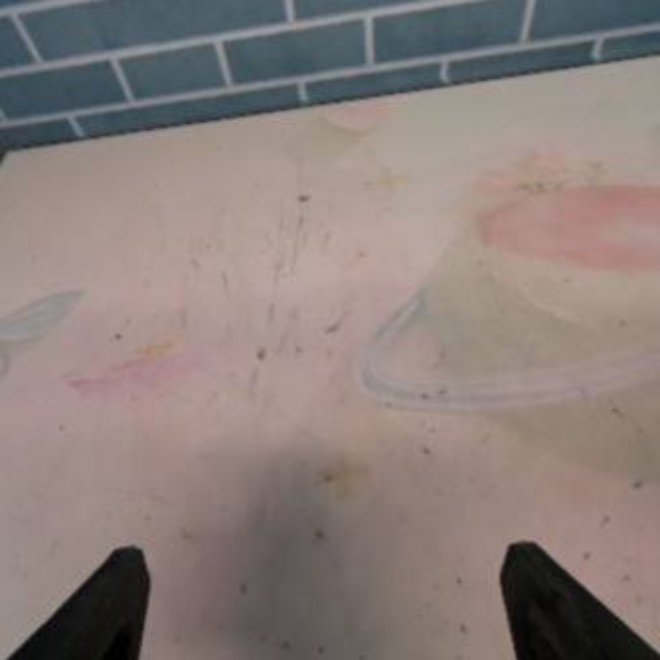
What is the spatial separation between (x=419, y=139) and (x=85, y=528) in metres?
0.33

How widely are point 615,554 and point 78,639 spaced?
0.19 meters

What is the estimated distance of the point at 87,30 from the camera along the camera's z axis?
40.6 cm

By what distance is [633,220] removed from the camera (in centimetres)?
29.4

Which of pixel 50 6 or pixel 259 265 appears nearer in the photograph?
pixel 259 265

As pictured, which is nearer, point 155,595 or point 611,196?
point 155,595

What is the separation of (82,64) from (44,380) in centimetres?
30.1

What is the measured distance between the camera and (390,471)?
0.693 feet

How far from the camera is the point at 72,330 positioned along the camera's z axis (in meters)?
0.29

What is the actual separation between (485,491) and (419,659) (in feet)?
0.23

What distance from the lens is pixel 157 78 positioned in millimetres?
435

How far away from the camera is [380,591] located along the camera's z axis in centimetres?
18.0

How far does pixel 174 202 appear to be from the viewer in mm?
359

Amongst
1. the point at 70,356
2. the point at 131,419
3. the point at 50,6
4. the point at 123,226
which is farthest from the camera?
the point at 50,6

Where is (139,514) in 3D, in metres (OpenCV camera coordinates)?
(-0.088, 0.085, 0.210)

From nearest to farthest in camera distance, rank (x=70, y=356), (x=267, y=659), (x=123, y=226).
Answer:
(x=267, y=659) < (x=70, y=356) < (x=123, y=226)

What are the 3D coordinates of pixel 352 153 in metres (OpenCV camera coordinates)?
(0.016, -0.129, 0.372)

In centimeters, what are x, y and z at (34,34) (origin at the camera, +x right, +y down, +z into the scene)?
(-24.0, -23.7, 40.6)

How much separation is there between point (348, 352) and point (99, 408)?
0.448 ft

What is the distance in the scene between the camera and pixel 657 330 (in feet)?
0.80

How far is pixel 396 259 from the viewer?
29.6 cm

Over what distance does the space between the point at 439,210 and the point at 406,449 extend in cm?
16.9

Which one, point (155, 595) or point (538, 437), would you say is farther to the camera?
point (538, 437)
